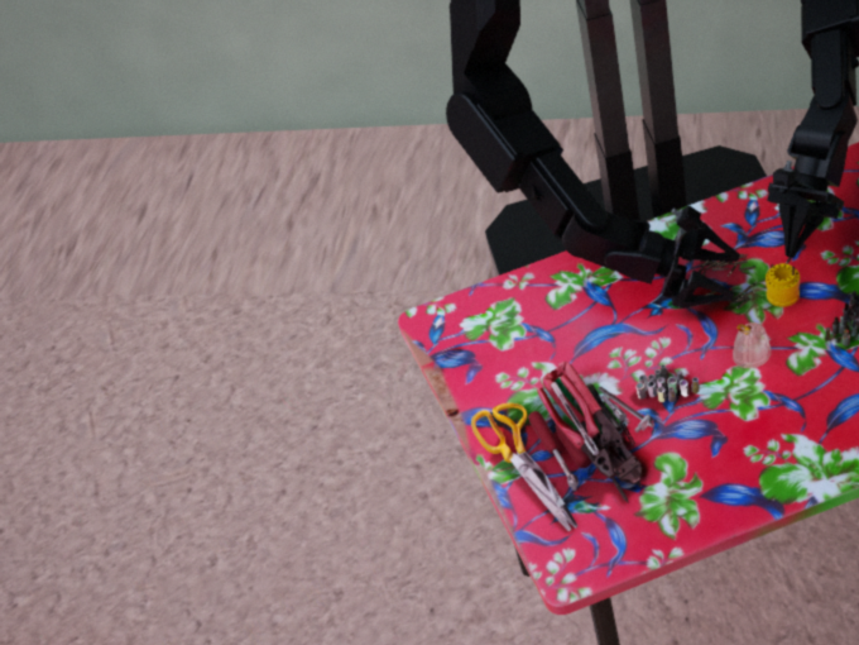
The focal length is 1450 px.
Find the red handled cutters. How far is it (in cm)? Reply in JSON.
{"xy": [572, 434], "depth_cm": 204.5}
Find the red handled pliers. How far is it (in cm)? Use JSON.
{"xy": [628, 474], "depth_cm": 201.7}
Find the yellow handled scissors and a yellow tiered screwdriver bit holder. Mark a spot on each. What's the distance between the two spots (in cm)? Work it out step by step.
Yellow handled scissors: pixel (560, 514), depth ≈ 200.3 cm
Yellow tiered screwdriver bit holder: pixel (776, 286), depth ≈ 215.8 cm
Gap across the image ≈ 46.2 cm
Depth gap = 215.8 - 200.3 = 15.5 cm
Distance = √(gap across the image² + depth gap²) = √(46.2² + 15.5²) = 48.7 cm
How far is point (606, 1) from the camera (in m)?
2.417
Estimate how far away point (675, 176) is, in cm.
272.4
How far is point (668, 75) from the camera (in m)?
2.552
